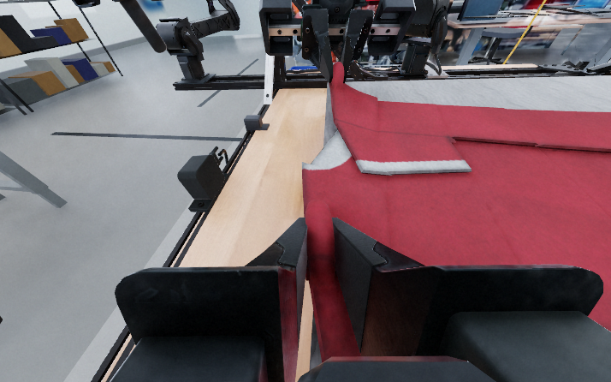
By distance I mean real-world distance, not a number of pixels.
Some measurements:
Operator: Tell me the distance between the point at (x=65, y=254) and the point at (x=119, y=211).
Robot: Approx. 35.7 centimeters
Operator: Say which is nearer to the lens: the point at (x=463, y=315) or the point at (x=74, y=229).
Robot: The point at (x=463, y=315)
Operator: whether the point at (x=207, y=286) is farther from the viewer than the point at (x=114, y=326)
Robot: No
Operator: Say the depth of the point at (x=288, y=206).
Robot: Approx. 25.7 centimeters
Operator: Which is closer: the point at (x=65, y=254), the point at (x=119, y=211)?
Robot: The point at (x=65, y=254)
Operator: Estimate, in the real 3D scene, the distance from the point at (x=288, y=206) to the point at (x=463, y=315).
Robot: Approx. 22.8 centimeters
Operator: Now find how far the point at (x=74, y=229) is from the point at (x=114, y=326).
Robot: Approx. 87.9 centimeters
